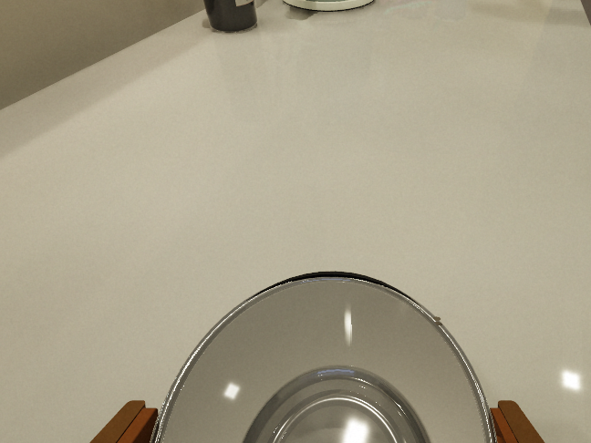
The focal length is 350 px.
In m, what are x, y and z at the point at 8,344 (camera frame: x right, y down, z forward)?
(-0.135, 0.056, 0.207)

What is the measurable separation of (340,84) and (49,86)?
0.300 meters

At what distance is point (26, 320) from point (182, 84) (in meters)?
0.251

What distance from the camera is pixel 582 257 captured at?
18.7 cm

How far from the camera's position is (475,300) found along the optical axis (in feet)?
0.596

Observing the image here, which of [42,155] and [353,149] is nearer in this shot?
[353,149]

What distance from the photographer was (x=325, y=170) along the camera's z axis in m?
0.262

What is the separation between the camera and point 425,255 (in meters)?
0.203

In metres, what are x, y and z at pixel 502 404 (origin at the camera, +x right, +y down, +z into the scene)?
(0.047, 0.040, 0.078)

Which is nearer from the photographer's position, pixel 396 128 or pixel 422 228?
pixel 422 228

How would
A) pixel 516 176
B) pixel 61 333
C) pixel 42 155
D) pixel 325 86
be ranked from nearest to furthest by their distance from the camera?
1. pixel 61 333
2. pixel 516 176
3. pixel 42 155
4. pixel 325 86

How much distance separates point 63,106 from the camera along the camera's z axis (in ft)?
1.188

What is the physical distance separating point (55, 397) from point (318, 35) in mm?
429

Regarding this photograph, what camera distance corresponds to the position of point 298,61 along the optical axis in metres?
0.387

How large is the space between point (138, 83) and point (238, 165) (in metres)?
0.189

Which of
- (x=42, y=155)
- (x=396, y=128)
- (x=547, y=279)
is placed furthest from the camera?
(x=42, y=155)

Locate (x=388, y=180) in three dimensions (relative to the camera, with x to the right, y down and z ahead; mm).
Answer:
(71, -32, 247)

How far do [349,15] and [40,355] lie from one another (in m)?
0.503

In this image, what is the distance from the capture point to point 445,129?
0.278 metres

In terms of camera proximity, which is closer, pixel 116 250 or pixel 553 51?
pixel 116 250

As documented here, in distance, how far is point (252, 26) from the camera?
1.521ft

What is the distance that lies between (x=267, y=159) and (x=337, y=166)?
0.056 meters

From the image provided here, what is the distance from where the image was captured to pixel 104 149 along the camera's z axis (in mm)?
308
